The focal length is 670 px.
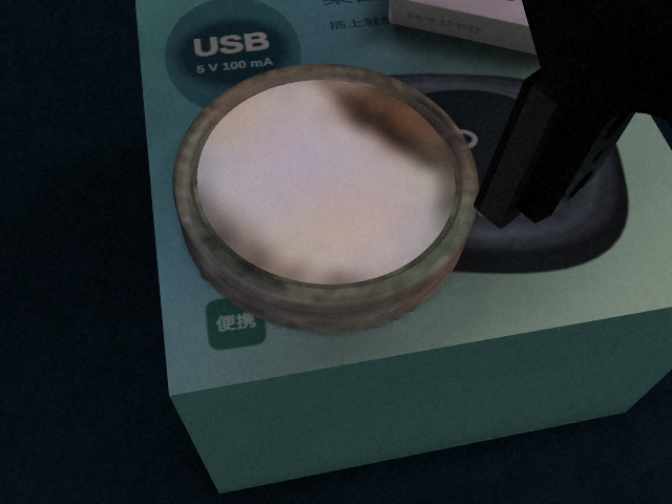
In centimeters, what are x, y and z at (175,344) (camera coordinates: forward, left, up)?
(17.0, 4.1, -2.4)

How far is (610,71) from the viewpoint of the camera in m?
0.092

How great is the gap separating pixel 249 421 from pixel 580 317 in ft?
0.314

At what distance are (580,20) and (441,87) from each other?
133 millimetres

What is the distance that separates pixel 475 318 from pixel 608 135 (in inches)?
2.97

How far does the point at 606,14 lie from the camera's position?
8.9 cm

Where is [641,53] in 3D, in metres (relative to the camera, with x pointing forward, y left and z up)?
(0.093, -0.042, 0.028)

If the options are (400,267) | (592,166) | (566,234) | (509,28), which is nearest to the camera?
(592,166)

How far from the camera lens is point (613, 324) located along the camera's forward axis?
0.186 metres

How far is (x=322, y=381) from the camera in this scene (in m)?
0.176

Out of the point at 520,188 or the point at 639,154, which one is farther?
the point at 639,154

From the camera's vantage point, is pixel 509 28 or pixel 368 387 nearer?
pixel 368 387

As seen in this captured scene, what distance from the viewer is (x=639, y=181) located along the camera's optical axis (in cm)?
20.6

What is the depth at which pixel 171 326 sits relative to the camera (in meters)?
0.173

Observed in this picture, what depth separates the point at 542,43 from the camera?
98 mm

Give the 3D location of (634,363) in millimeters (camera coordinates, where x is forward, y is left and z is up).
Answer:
(219, -97, -36)

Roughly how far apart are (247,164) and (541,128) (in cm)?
9.4

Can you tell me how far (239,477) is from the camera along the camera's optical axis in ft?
0.761

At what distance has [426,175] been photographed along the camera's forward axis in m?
0.184

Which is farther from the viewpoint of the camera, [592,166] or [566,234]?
[566,234]

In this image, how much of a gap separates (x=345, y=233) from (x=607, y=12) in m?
0.094

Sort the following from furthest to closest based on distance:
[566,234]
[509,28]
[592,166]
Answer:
1. [509,28]
2. [566,234]
3. [592,166]

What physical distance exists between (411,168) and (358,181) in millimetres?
15
